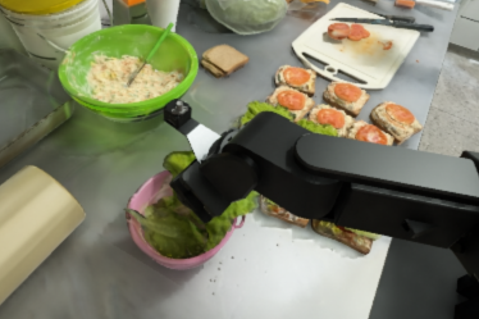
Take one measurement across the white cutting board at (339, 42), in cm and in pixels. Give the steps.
True span ≈ 27.8 cm
Opposite edges: (306, 29), (399, 67)
Span in the image = √((399 − 306)² + (67 − 29)²) = 100 px
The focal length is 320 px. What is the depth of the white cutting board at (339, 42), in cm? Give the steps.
Depth = focal length × true span ÷ span in the image = 320 × 27.8 ÷ 100 = 89.0 cm
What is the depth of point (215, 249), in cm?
44.5
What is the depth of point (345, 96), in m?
0.75
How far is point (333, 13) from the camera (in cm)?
104.0
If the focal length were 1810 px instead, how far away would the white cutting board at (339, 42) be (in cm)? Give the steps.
Depth = focal length × true span ÷ span in the image = 1810 × 27.8 ÷ 100 = 503.2 cm
